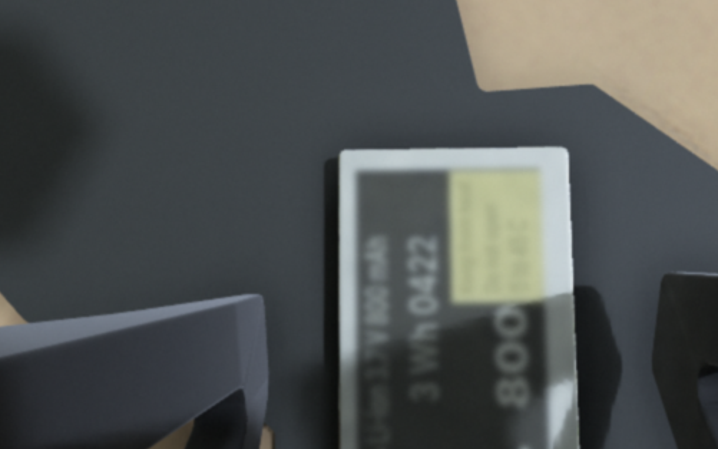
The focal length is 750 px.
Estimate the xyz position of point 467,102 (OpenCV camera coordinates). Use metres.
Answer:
(0.017, -0.019, 0.115)

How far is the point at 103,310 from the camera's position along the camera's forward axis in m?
0.12

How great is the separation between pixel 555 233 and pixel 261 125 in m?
0.05

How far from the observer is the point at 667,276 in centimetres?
9.4

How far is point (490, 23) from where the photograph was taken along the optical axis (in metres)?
0.12

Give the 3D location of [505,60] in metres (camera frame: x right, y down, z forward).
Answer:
(0.023, -0.026, 0.117)

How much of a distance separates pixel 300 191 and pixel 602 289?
0.05 m

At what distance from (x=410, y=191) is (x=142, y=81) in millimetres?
45

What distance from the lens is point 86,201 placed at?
0.12 m

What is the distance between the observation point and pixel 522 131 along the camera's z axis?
11.4 cm

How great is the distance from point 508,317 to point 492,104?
0.03 meters

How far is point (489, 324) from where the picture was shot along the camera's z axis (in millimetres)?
105

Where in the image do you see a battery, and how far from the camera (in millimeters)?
[440, 383], 105 millimeters

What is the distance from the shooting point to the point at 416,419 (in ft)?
0.34

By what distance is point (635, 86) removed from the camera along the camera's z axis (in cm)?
11.5
